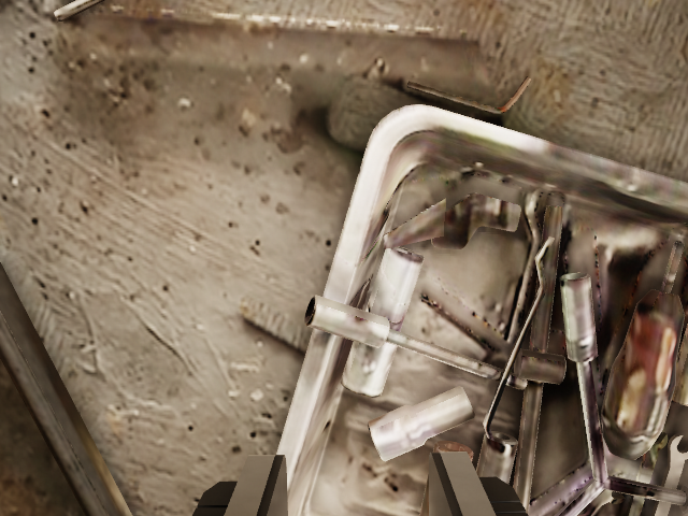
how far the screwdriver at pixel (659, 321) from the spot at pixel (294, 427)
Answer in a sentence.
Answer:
A straight line from the screwdriver at pixel (659, 321) to the spot at pixel (294, 427) would be 0.22 m long.
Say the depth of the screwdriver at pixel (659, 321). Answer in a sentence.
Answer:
The z-distance from the camera to the screwdriver at pixel (659, 321) is 0.48 m.
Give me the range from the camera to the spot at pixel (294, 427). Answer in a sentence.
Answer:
In camera coordinates, the spot at pixel (294, 427) has a depth of 0.49 m.
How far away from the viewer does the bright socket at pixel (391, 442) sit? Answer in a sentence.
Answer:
Looking through the camera, the bright socket at pixel (391, 442) is about 0.49 m away.
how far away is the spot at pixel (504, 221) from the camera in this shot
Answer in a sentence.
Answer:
From where the picture was taken, the spot at pixel (504, 221) is about 0.49 m away.
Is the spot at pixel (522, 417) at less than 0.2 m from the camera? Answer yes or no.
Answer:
no
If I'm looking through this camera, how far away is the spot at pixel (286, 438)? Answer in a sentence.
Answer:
The spot at pixel (286, 438) sits 0.49 m from the camera.
